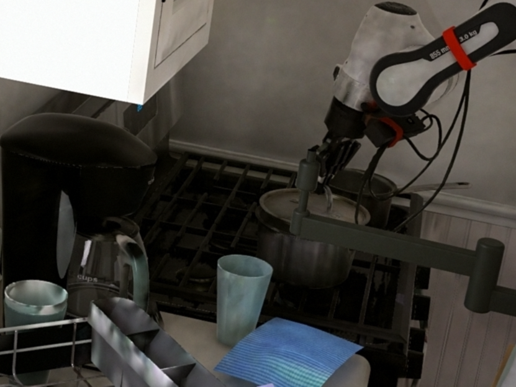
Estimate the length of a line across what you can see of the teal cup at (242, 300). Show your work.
Physical size: about 7.3 cm
Edges: (217, 300), (263, 301)
Size in pixels = sqrt((263 - 217)^2 + (301 - 300)^2) = 46 px
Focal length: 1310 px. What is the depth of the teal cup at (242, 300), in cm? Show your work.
Distance = focal length * physical size / size in pixels = 1310 * 7.3 / 46 = 207.9 cm
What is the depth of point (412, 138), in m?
2.880
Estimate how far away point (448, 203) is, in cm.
288.8
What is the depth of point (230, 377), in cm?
198.9
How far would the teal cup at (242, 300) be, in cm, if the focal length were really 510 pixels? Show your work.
Distance = focal length * physical size / size in pixels = 510 * 7.3 / 46 = 80.9 cm
